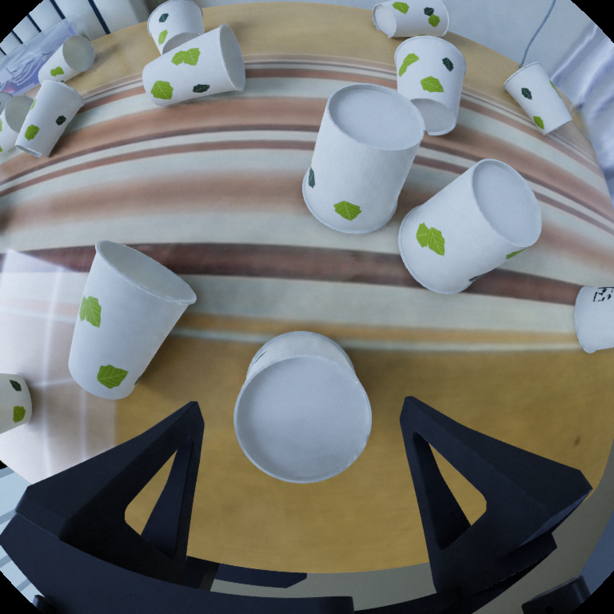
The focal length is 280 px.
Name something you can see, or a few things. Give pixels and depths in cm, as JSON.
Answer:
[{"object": "white leaf cup", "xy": [426, 66], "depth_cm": 15.5}]

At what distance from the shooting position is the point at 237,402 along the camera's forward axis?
0.096 metres

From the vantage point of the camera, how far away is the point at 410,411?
98mm

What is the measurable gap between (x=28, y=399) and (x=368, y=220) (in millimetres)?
345

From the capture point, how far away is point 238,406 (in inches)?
3.89

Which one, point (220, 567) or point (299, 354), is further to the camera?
point (220, 567)

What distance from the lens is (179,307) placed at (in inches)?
5.73

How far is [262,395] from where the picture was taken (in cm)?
10.1

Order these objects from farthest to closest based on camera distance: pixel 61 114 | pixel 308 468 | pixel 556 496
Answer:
pixel 61 114, pixel 308 468, pixel 556 496

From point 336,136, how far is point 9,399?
0.327 metres

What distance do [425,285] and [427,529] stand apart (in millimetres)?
155

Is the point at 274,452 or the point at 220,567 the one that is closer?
the point at 274,452

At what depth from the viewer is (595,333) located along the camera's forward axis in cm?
16.6

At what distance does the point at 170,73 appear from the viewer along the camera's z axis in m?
0.160

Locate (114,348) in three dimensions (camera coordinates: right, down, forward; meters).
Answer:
(-0.106, 0.023, 0.127)

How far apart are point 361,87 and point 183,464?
7.79 inches

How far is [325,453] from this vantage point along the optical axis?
9.9cm

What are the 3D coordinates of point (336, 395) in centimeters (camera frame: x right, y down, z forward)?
(1.1, 3.4, 10.2)
